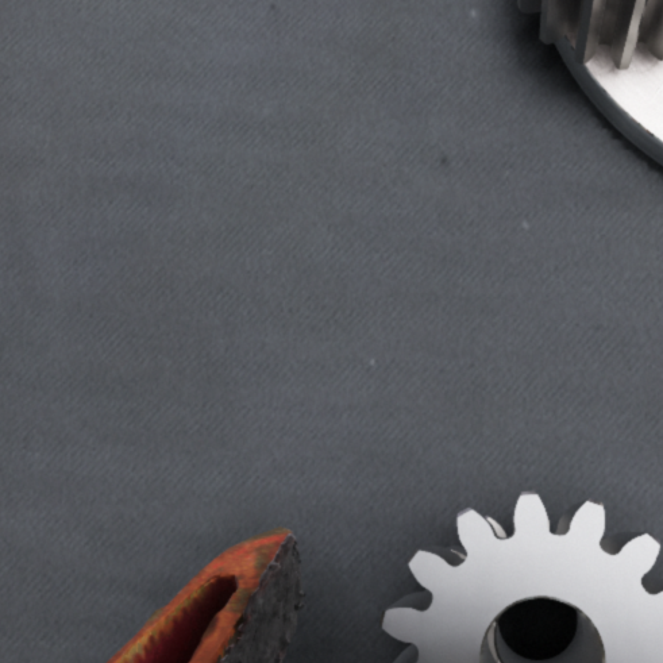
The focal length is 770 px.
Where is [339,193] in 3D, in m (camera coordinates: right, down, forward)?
(0.003, -0.028, 0.168)

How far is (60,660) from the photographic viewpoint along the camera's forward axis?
0.511ft

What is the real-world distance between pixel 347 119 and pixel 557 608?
0.11 m

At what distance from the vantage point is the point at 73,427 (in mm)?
167

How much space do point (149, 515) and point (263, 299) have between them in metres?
0.05

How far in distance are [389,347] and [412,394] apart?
0.01 m

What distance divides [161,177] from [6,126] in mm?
37

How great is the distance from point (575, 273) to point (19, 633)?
0.430 feet

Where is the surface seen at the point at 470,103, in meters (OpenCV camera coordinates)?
(0.030, -0.047, 0.166)

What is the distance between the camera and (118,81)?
0.608 feet

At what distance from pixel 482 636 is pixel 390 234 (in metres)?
0.09

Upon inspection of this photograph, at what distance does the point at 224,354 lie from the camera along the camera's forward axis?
16.4 cm

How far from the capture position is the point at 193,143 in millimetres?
178

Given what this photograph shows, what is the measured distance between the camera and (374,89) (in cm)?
17.2

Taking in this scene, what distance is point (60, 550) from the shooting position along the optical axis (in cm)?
16.2

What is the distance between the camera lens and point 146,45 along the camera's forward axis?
0.610 feet

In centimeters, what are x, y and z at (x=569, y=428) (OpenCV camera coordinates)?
(4.7, 1.9, 14.5)

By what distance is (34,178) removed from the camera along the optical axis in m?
0.18
